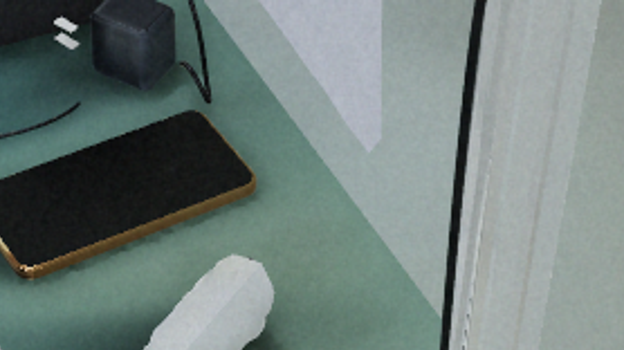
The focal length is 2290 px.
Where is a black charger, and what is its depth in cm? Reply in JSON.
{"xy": [149, 37], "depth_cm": 133.7}
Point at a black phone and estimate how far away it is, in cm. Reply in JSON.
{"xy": [180, 164], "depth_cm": 131.5}
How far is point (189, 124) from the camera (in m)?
1.338
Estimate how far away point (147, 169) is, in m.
1.310
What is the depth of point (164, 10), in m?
1.351
